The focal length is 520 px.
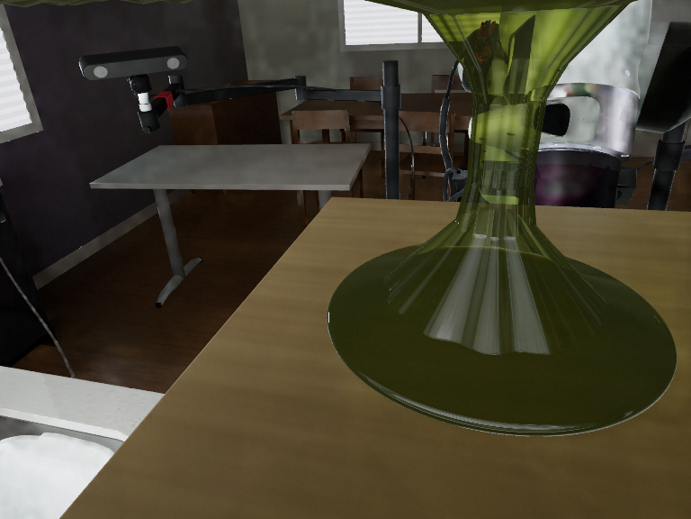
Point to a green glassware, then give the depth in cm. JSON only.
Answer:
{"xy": [453, 324], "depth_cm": 15.9}

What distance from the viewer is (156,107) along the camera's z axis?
0.97 metres

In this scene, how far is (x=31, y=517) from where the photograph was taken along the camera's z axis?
968mm

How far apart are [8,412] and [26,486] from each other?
5.54 inches

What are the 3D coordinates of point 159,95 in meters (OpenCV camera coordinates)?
(-0.366, -0.321, 1.022)

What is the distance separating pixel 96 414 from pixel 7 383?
23.6 centimetres

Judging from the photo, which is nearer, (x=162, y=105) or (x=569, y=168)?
(x=569, y=168)

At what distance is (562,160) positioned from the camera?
39.9cm

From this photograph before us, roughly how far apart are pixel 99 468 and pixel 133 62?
0.69 metres

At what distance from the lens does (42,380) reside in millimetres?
1008

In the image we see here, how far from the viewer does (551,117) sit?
1.235 ft

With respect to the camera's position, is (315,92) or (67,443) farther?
(315,92)

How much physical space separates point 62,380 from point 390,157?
2.739 feet

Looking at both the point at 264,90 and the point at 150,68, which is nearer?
the point at 150,68

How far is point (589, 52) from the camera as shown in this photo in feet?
1.28

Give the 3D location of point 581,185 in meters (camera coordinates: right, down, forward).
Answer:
(0.180, -0.057, 0.396)

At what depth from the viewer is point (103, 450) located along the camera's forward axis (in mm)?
873

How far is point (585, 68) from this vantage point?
0.39 meters
